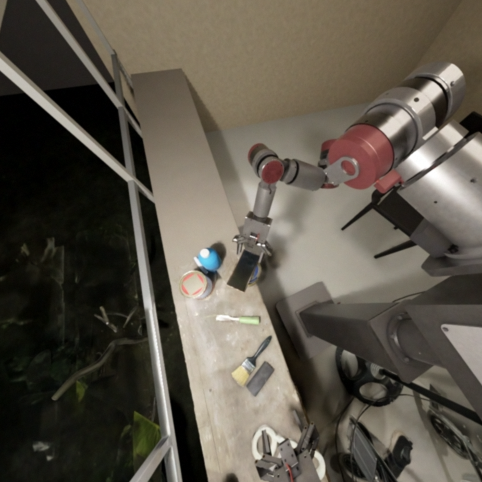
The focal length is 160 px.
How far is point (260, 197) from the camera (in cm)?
44.7
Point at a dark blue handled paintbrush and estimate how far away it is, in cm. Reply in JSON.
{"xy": [245, 370], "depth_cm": 66.4}
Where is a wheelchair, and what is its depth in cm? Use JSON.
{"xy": [464, 449], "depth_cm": 92.8}
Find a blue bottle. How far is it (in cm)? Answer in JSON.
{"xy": [216, 263], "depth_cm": 72.5}
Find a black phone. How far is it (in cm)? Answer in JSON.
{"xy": [246, 266], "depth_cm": 66.7}
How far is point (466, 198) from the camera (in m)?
0.214
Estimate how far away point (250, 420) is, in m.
0.625
